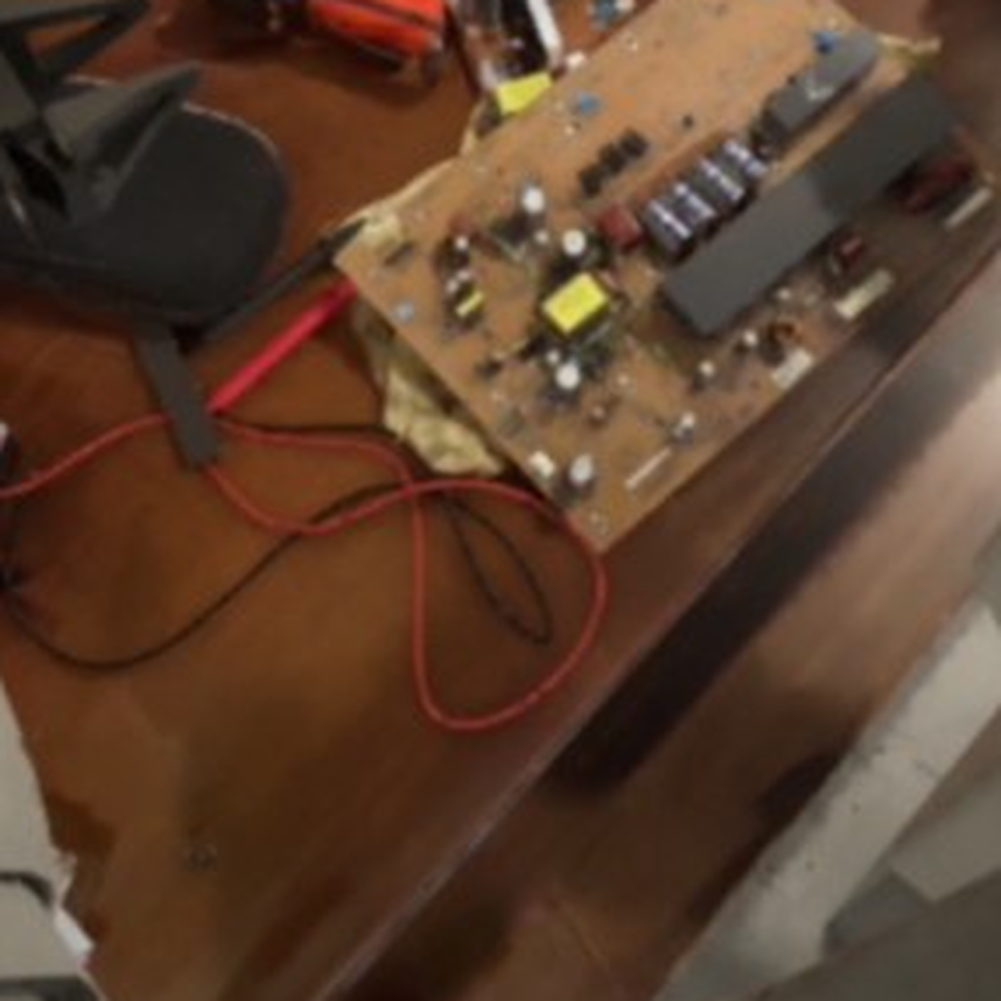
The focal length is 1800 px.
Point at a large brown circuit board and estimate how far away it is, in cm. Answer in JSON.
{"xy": [866, 176], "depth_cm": 101.8}
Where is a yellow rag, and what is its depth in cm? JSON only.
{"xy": [453, 425], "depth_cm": 99.9}
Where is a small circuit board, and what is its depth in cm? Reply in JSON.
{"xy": [530, 36], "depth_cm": 109.8}
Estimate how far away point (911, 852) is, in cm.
102.1
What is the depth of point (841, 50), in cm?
104.3
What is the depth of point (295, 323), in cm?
103.4
